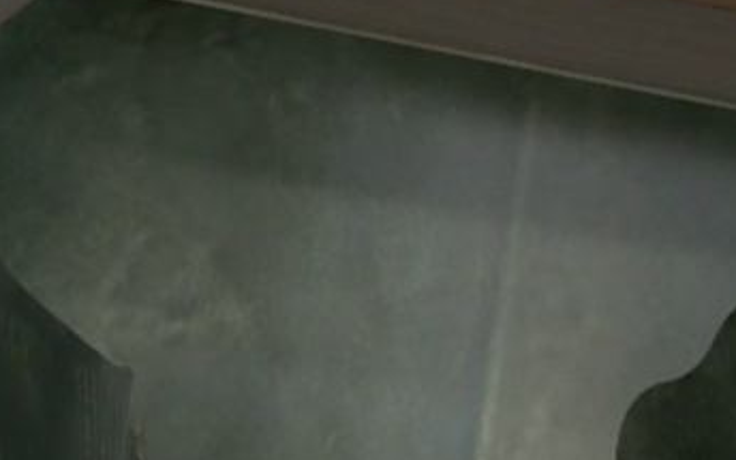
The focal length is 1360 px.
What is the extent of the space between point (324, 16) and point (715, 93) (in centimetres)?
5.2

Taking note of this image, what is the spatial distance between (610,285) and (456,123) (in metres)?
0.030

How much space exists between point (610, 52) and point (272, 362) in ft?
0.180

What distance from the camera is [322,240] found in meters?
0.169

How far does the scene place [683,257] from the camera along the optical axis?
184 millimetres

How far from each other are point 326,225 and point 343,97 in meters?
0.016

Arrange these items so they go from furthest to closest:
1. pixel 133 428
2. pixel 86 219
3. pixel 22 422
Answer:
pixel 86 219
pixel 133 428
pixel 22 422

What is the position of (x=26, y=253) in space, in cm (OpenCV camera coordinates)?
(-4.0, 0.3, 15.9)

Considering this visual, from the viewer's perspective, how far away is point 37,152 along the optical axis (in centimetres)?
15.9

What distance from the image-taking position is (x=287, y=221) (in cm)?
16.8

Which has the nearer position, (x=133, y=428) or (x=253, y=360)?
(x=133, y=428)

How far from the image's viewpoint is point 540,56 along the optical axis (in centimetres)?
16.7

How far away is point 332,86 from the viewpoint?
17.0 cm

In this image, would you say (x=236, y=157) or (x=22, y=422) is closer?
(x=22, y=422)

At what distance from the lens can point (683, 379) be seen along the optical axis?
64mm

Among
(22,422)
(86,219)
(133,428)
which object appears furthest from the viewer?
(86,219)

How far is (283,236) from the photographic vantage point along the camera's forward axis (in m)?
0.168

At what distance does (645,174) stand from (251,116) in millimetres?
54

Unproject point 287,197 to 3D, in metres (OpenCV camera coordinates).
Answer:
(-0.010, -0.004, 0.168)

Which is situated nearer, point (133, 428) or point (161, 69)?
point (133, 428)

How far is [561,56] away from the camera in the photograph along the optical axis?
0.543 feet

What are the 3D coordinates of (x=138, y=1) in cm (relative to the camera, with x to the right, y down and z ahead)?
(-2.8, -2.8, 16.2)

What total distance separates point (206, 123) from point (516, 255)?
4.4 cm
